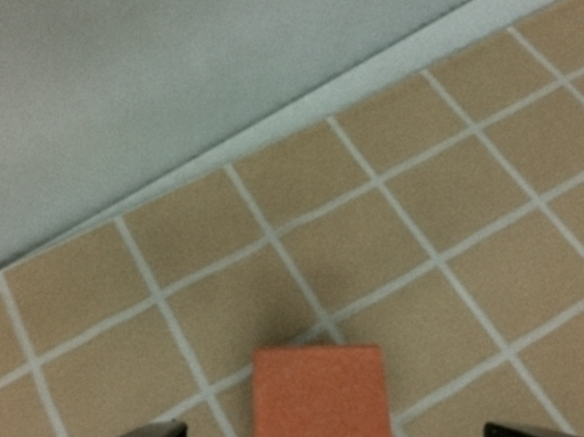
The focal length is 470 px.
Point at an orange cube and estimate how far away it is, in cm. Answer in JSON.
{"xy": [302, 405], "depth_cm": 12.0}
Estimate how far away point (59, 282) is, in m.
0.170
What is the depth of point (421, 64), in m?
0.208
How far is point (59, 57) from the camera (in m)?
0.129
